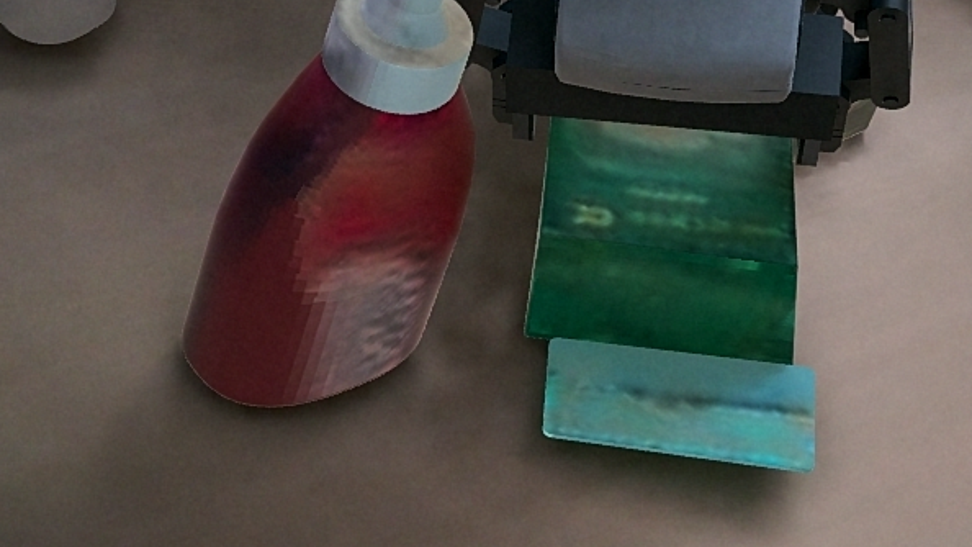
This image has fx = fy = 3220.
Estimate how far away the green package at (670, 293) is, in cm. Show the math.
True span ≈ 8.4 cm
Opposite edges: (530, 281), (795, 304)
Span in pixels = √((795 − 530)² + (304 − 281)²) = 266 px
Distance from the camera = focal length × true span ÷ span in pixels = 3220 × 8.4 ÷ 266 = 101.7 cm
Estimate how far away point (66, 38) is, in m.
1.063
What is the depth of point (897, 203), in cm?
113.6
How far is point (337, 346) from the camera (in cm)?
96.6
